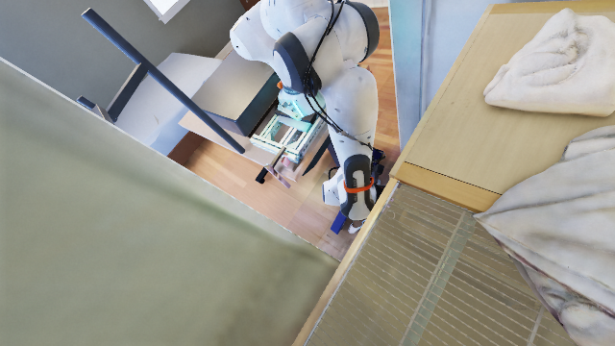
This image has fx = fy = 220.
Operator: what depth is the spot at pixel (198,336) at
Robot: 51.1 cm
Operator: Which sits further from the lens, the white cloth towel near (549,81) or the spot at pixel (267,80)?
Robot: The spot at pixel (267,80)
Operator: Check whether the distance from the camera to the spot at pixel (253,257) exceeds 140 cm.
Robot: No
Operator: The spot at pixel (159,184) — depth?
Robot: 33.0 cm
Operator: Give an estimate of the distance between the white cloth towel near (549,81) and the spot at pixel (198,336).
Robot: 89.6 cm
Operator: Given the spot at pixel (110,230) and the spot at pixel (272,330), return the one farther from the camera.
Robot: The spot at pixel (272,330)
